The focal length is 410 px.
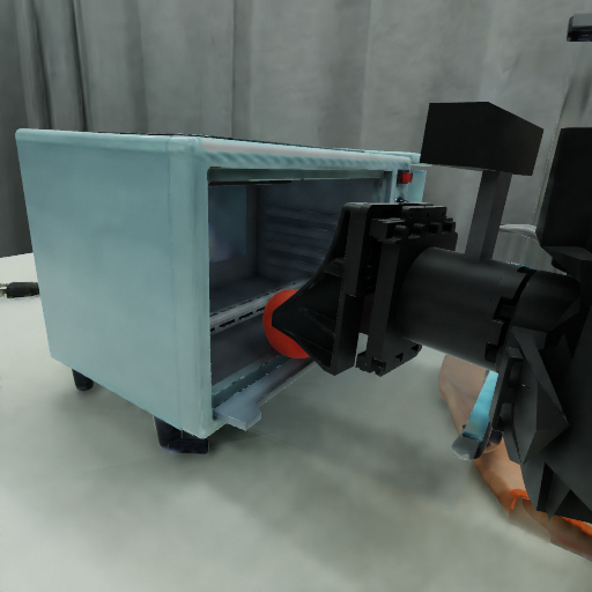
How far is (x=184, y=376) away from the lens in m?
0.243

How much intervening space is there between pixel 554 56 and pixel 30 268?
0.981 metres

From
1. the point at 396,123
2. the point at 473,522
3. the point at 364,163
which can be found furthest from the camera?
the point at 396,123

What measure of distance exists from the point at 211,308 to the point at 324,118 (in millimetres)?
858

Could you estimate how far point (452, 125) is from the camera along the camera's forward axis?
0.174m

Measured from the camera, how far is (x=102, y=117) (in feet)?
4.565

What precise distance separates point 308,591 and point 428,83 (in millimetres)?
964

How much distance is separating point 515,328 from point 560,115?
31.20 inches

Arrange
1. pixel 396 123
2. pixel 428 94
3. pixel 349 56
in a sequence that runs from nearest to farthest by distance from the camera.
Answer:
1. pixel 428 94
2. pixel 396 123
3. pixel 349 56

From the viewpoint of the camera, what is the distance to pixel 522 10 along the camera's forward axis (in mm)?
745

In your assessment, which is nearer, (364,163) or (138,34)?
(364,163)

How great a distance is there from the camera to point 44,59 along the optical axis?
1428 millimetres

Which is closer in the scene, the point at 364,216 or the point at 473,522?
the point at 364,216

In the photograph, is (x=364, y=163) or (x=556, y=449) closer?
(x=556, y=449)

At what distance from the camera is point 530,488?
142 millimetres

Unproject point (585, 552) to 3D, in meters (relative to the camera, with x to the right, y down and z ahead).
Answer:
(0.158, 0.139, 0.223)

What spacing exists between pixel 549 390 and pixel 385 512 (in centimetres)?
15.3

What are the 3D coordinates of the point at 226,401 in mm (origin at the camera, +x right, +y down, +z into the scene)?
(-46, 69, 269)

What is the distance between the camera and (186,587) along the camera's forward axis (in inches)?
7.72

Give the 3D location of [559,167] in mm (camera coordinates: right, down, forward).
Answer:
(108, -53, 168)

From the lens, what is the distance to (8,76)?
1442 millimetres

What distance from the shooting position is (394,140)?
38.11 inches

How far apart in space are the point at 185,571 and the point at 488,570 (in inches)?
6.08
